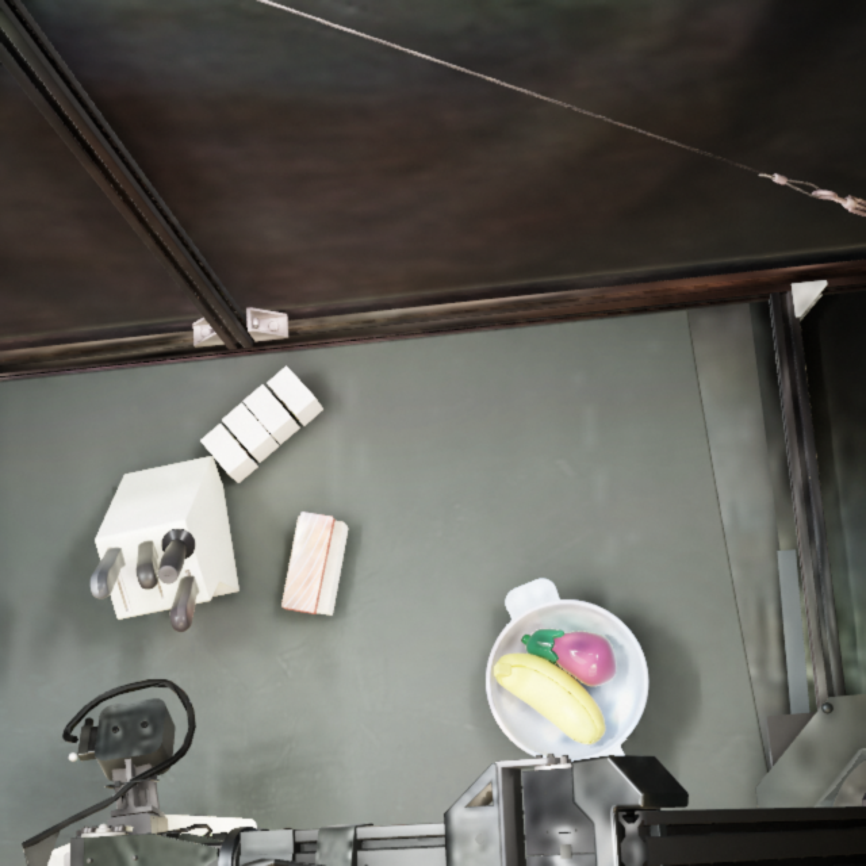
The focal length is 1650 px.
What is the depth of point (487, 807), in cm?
89.0
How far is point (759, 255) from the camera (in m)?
1.279
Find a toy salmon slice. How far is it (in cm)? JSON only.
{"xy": [307, 535], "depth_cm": 127.3}
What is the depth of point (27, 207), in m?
1.091
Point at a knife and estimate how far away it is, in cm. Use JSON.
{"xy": [181, 608], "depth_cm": 114.6}
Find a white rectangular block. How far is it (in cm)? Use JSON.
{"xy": [215, 443], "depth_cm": 129.8}
